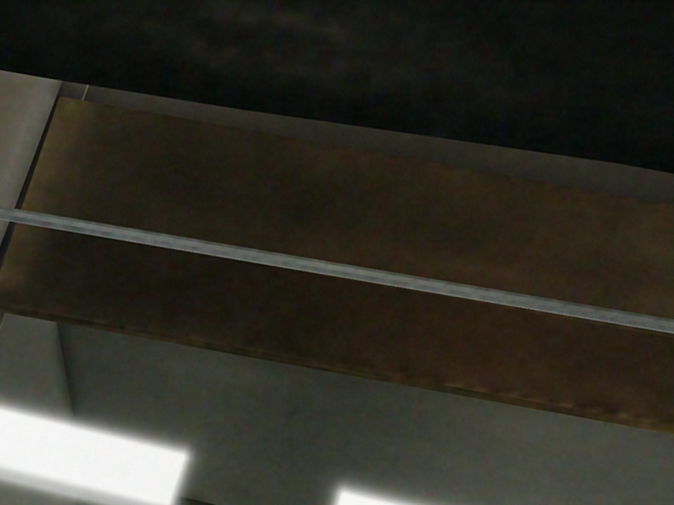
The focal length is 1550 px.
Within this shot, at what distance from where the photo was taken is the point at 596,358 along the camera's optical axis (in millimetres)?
400

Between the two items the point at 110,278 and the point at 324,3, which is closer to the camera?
the point at 324,3

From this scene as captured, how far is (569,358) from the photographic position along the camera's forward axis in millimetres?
400

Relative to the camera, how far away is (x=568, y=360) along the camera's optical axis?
399 mm

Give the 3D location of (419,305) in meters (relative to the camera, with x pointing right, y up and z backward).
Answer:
(0.022, -0.014, -0.407)

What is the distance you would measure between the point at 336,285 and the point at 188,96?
149 mm

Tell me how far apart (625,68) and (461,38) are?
0.028m

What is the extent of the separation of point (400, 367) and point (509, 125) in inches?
5.78

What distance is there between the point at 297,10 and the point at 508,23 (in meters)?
0.037

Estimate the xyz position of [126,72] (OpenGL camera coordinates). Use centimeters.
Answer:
(-3.6, 3.1, -26.7)

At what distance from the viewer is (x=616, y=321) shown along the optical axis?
0.792ft

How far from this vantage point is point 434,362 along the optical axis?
15.70 inches

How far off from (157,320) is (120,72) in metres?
0.145

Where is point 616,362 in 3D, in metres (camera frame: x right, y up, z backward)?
(0.072, -0.028, -0.399)

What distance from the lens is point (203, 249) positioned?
0.812 feet

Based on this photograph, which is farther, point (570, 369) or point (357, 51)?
point (570, 369)

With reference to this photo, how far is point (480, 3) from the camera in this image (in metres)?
0.271

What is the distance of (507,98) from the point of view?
26.1 centimetres

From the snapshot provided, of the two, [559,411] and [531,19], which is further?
[559,411]

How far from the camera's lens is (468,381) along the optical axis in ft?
1.299

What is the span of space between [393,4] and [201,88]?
0.121 feet
